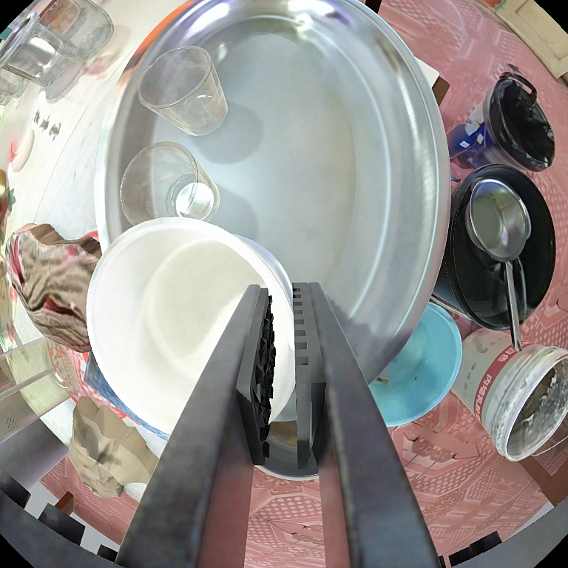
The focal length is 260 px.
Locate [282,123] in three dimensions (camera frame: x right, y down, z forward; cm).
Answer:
(-0.1, -11.3, 15.9)

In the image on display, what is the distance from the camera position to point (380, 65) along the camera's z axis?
13.2 centimetres

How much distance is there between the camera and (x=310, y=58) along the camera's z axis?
0.491ft

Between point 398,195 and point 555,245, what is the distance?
1.668 ft

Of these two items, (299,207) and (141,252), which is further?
(299,207)

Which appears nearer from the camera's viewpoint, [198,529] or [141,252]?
[198,529]

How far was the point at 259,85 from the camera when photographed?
6.14 inches

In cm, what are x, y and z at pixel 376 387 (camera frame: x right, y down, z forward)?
(28.6, 32.2, 73.0)

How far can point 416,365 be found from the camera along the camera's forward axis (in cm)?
71.6

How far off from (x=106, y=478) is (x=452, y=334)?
767 mm

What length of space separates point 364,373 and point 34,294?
0.281 meters

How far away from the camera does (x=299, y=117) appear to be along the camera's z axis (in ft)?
0.519

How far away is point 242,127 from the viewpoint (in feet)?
0.530

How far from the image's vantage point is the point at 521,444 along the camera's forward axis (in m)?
0.419

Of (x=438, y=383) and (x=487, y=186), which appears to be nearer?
(x=487, y=186)

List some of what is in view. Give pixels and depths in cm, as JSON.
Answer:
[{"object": "crumpled beige cloth", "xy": [95, 446], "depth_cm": 18.8}]

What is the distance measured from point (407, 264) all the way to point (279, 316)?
0.303 feet

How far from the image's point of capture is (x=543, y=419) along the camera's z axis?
422mm
